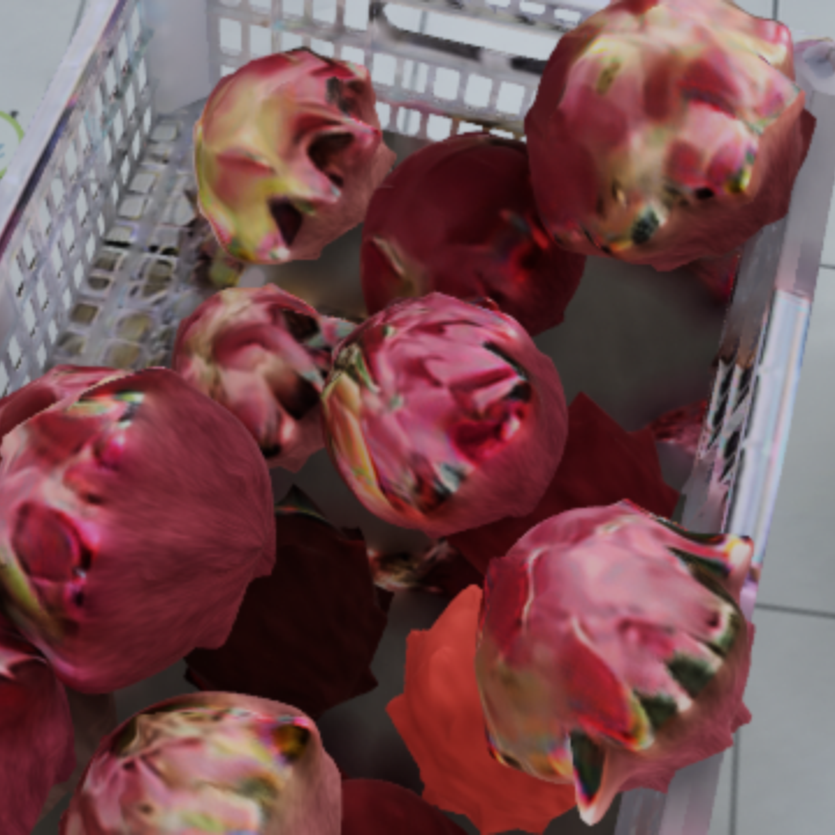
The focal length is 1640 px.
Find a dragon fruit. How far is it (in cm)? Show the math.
Position in the image: (576, 685)
Endpoints: (606, 809), (622, 501)
Size in the image = sqrt((622 - 606)^2 + (809 - 501)^2) = 308 px
Real size ≈ 10.2 cm
Depth = focal length * real size / size in the image = 1640 * 10.2 / 308 = 54.3 cm
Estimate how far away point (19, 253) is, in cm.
70.2
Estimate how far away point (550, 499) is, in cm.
63.8
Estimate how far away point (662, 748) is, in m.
0.523
